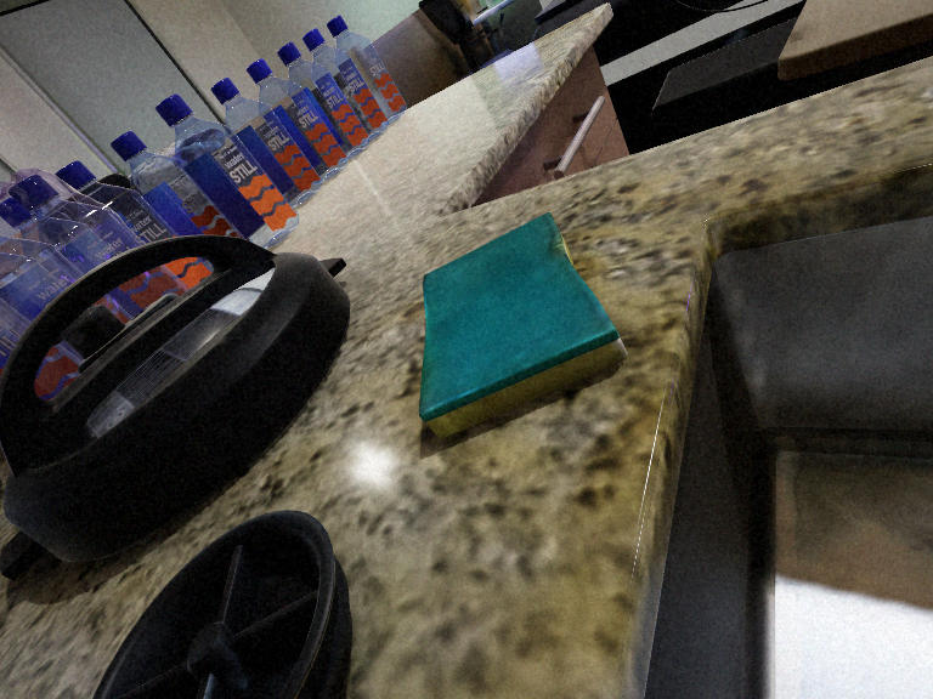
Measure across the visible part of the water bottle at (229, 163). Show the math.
Physical span ≈ 7.5 cm
Opposite edges: (199, 191), (246, 149)
Span in the image = √((246 − 199)² + (191 − 149)²) = 63 px
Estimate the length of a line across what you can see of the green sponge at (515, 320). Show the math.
Physical span ≈ 7.2 cm
Opposite edges: (422, 367), (587, 285)
Span in the image = √((587 − 422)² + (367 − 285)²) = 184 px
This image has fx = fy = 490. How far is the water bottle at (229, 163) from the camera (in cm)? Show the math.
Distance from the camera = focal length × physical span ÷ span in the image = 490 × 7.5 ÷ 63 = 58.3 cm
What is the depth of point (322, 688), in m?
0.118
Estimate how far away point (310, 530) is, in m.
0.145
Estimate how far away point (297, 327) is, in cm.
25.9
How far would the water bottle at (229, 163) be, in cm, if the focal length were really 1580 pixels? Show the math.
Distance from the camera = focal length × physical span ÷ span in the image = 1580 × 7.5 ÷ 63 = 188.1 cm
